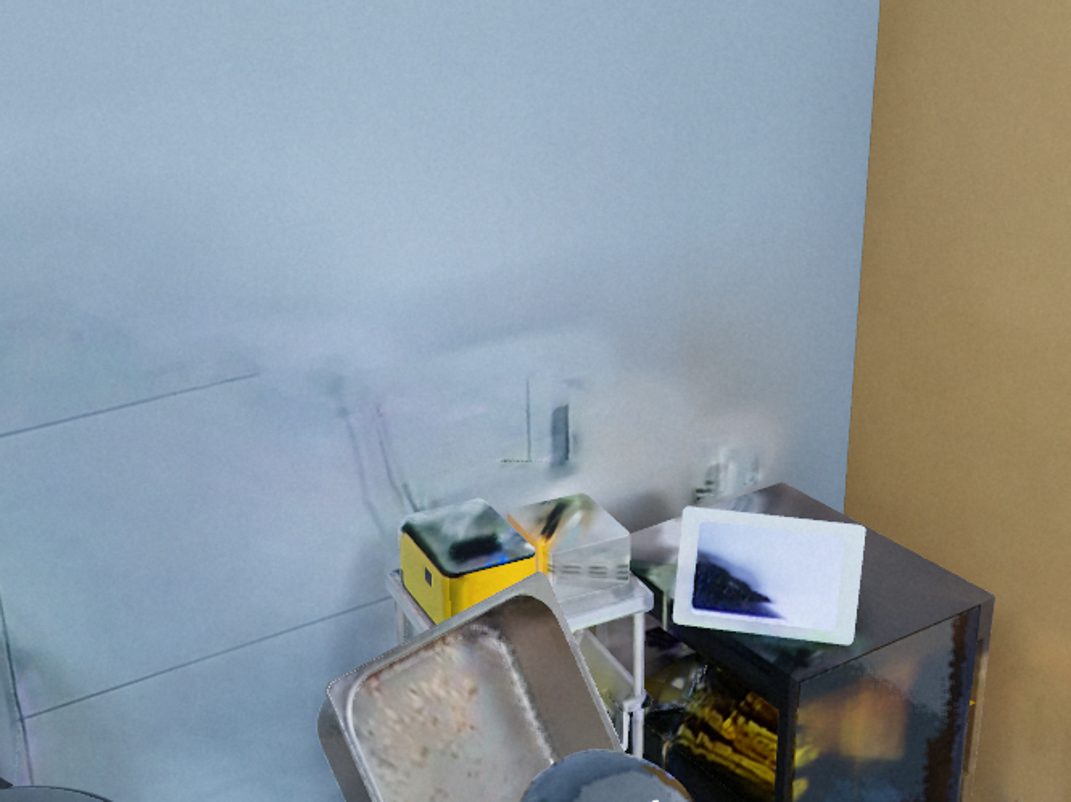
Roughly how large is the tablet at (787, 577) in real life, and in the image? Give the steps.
Actual span ≈ 25.6 cm
Endpoints: (678, 565), (859, 585)
Apparent span = √((859 - 678)² + (585 - 565)²) = 182 px
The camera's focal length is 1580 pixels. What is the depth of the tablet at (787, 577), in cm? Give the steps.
Distance = focal length · actual span / apparent span = 1580 · 25.6 / 182 = 222.2 cm
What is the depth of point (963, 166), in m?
2.450
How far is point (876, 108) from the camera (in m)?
2.576
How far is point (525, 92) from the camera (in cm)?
220.1
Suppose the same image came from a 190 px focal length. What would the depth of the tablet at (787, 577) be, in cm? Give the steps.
Distance = focal length · actual span / apparent span = 190 · 25.6 / 182 = 26.7 cm
